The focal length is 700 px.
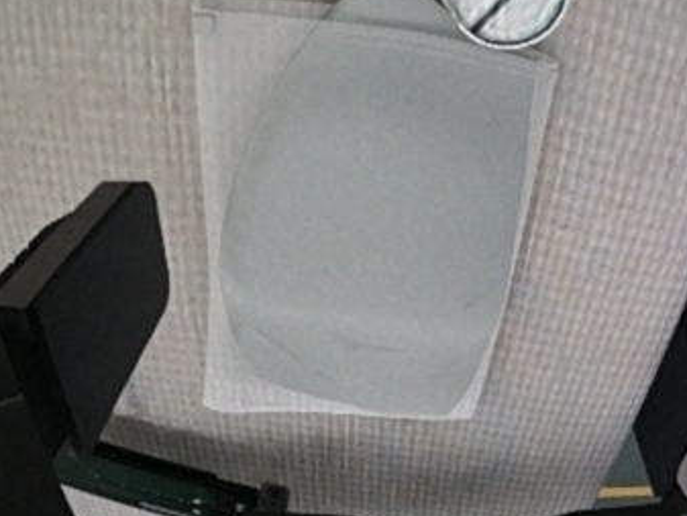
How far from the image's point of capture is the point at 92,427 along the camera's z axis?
0.082 meters

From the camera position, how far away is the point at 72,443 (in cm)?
8.0

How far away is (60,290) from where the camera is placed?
0.075 metres

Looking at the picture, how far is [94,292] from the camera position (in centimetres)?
8.4

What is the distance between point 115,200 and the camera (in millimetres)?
93

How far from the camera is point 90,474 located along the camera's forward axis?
517 mm

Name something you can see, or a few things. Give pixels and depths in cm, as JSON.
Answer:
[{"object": "pale grey package", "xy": [321, 137], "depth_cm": 33.9}]

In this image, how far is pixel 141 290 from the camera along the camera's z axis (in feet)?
0.326

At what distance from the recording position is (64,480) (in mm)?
530
